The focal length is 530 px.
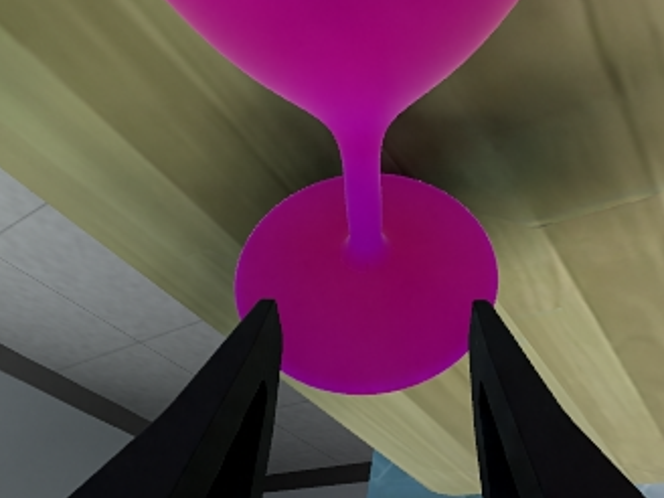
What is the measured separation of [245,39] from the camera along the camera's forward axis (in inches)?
2.73

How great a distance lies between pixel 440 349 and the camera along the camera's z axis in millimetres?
137

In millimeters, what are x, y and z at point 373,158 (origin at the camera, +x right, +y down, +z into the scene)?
(10, -21, 119)

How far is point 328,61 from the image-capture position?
2.75 inches

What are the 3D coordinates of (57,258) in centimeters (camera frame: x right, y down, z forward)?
(-81.3, 0.8, 174.6)

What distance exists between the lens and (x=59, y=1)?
154 millimetres

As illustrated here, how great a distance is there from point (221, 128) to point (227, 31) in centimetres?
11.3

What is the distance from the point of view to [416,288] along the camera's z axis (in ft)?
0.48

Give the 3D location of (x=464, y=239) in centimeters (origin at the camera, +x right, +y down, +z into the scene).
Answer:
(4.0, -0.3, 15.7)

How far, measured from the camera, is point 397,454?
0.38 meters

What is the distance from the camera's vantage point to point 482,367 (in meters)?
0.10

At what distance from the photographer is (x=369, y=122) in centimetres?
10.0

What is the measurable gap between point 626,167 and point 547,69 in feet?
0.15

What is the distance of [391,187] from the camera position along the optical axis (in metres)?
0.17

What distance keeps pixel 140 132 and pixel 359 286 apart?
0.323 feet

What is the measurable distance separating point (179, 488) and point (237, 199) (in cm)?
14.5

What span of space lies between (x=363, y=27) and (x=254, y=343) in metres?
0.06
